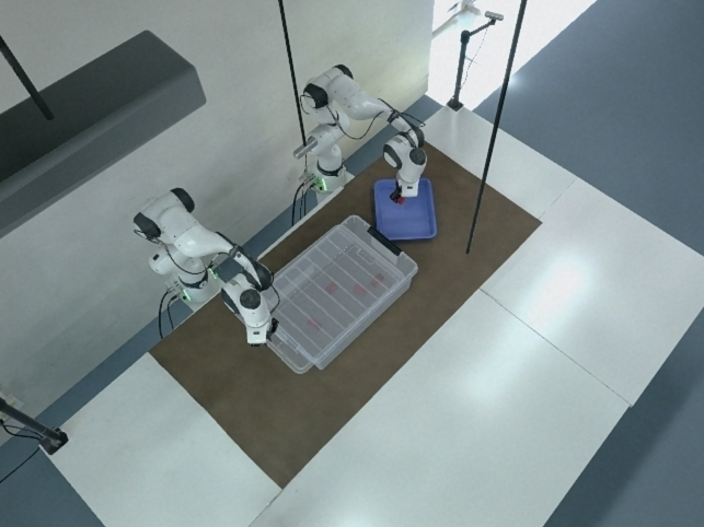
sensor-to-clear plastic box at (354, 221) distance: 2.64 m
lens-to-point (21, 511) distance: 2.99 m
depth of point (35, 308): 2.76 m
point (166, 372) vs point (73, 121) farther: point (166, 372)
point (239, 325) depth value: 2.59 m
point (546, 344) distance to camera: 2.47 m
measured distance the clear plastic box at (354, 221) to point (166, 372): 0.98 m
